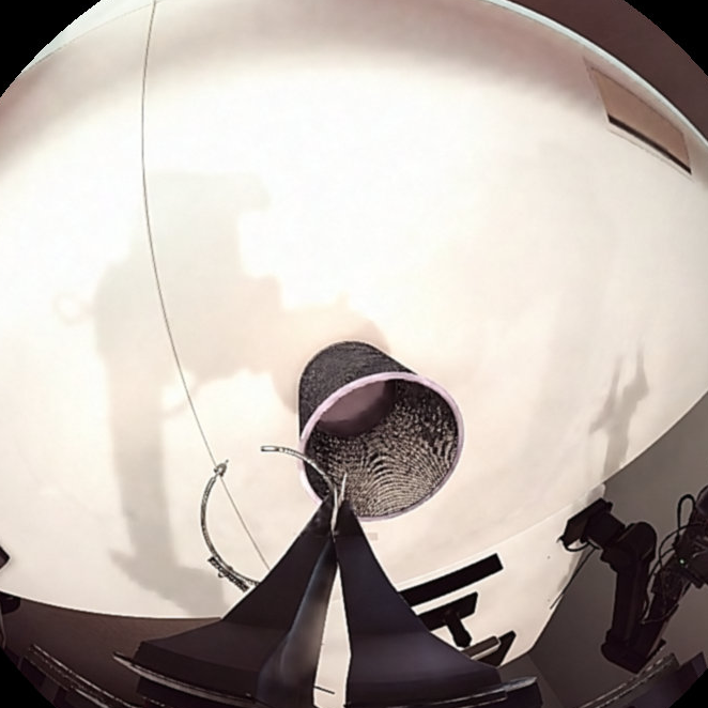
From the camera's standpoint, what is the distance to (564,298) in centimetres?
27.2

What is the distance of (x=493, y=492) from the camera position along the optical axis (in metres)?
0.316

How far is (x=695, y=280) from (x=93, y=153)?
91.8cm

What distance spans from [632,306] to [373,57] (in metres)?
0.423

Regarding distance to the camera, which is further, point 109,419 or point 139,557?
point 139,557

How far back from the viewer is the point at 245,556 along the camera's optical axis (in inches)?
10.55

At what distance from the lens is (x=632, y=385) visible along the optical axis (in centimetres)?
34.3

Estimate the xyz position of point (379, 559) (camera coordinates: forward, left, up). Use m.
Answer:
(0.306, -0.028, -0.236)

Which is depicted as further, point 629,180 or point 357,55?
point 629,180

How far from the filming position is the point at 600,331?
0.973ft

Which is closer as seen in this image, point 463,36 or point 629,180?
point 463,36

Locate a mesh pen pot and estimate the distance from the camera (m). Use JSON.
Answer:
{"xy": [355, 378], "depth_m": 0.147}

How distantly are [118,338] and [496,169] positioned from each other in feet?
1.128

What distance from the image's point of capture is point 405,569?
321mm

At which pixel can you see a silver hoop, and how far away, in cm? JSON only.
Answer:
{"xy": [236, 578], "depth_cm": 8.4}

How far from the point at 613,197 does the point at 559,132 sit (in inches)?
4.43

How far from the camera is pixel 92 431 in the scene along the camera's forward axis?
0.205 metres

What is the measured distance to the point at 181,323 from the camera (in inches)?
8.12

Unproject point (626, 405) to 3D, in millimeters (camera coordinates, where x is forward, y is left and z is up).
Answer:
(350, -420, -73)
